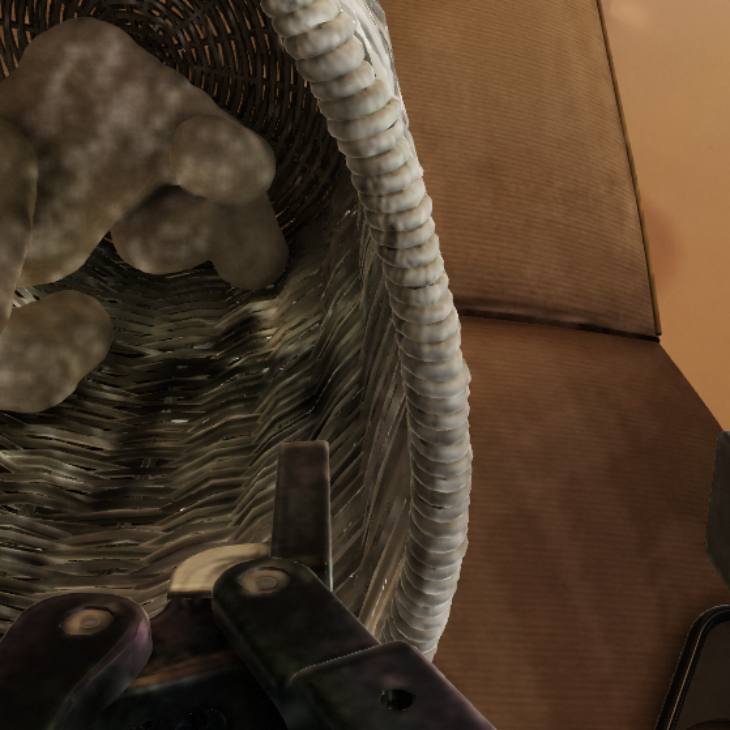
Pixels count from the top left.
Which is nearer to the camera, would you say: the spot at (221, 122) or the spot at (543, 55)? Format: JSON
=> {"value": "spot at (221, 122)"}
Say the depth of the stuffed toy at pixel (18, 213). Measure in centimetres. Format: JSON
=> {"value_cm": 34.7}
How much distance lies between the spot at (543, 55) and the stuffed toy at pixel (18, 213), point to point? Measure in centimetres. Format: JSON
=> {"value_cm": 33.2}
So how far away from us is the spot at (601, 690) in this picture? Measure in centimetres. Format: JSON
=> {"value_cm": 37.8}
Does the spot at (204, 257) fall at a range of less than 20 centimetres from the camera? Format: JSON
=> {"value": false}
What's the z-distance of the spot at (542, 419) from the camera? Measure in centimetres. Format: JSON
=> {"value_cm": 45.6}
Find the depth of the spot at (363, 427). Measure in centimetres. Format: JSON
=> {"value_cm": 29.6}
